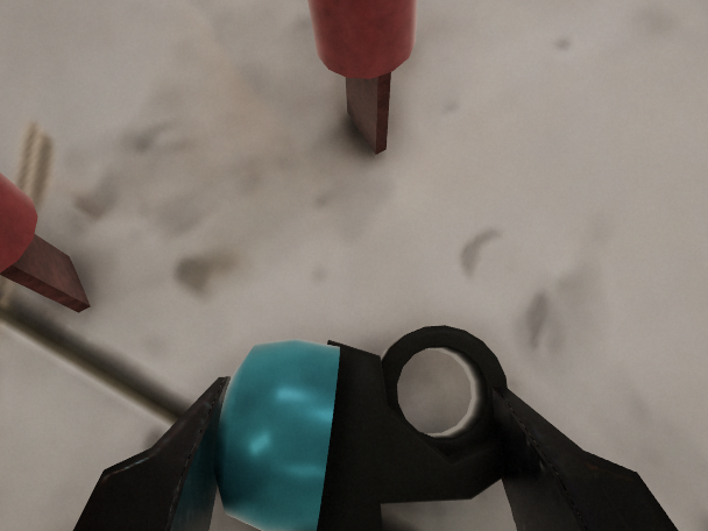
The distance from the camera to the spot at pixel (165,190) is 5.6 inches.
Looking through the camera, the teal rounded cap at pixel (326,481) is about 3.8 inches away.
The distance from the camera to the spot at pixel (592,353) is 5.5 inches.
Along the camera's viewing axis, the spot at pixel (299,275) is 5.5 inches out.
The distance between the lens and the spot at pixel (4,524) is 4.9 inches.
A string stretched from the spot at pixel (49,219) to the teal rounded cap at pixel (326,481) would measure 3.9 inches.
